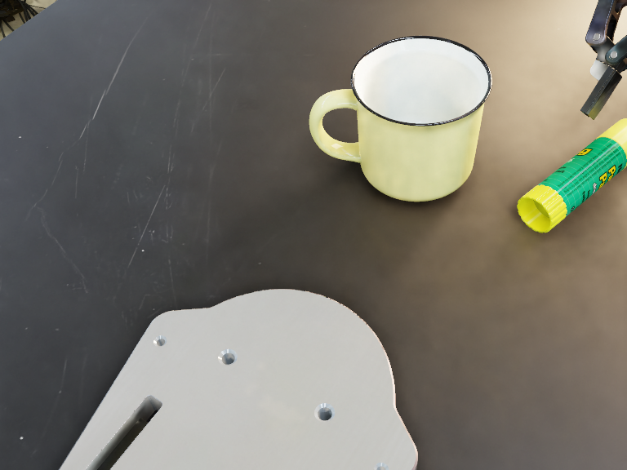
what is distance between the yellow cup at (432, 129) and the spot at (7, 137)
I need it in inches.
14.6 in
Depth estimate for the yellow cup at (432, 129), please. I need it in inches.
18.5 in
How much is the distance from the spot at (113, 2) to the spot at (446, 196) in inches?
16.6 in
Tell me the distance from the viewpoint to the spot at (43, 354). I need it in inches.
18.8 in
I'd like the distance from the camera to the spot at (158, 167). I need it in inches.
22.9 in
